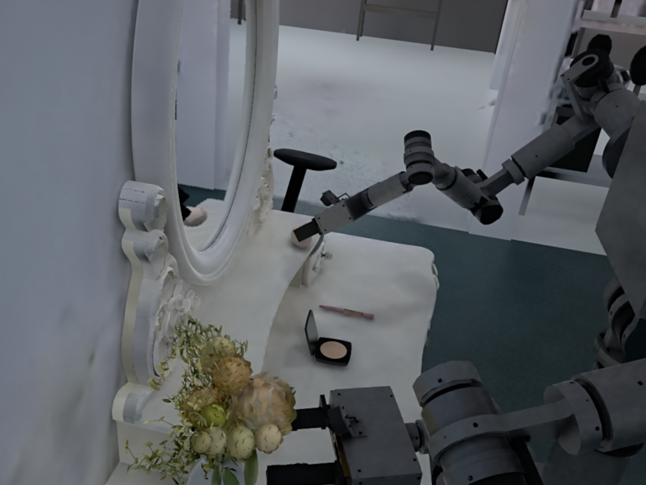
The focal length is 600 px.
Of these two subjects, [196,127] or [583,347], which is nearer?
[196,127]

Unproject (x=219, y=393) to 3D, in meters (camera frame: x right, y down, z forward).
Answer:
(-0.111, 0.162, 0.638)

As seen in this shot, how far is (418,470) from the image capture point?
2.263 ft

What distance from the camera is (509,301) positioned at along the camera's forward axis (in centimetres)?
281.4

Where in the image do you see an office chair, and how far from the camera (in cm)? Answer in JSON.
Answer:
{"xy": [310, 160], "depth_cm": 216.1}

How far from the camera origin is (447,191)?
1182 millimetres

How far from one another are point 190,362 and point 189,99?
40.2cm

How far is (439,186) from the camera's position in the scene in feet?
3.858

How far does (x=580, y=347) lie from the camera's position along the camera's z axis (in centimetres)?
255.7

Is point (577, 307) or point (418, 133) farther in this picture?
point (577, 307)

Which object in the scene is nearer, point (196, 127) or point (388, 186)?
point (196, 127)

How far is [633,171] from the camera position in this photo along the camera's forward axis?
0.980 metres

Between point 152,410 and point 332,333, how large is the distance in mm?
452

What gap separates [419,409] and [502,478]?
0.600 m

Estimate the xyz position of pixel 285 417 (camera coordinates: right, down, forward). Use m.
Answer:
(-0.041, 0.193, 0.663)

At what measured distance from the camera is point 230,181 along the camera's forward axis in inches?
45.02

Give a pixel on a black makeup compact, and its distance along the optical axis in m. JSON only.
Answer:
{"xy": [329, 348], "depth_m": 1.156}

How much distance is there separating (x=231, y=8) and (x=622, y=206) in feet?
2.361

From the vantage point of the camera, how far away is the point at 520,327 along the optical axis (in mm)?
2637
